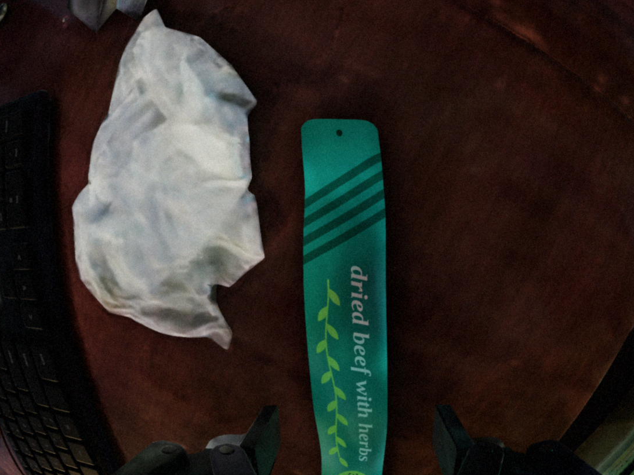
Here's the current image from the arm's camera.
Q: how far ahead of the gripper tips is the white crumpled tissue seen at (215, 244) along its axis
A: 8 mm from the fingertips.
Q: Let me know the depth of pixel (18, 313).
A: Estimated at 146 mm.
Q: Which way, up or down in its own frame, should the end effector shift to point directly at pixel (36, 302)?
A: Move the gripper up.
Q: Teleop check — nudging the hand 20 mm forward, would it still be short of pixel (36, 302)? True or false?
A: False
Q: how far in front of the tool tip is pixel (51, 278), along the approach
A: 10 mm from the fingertips.
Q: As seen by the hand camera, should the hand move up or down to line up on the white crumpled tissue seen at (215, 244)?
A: Nudge it up.
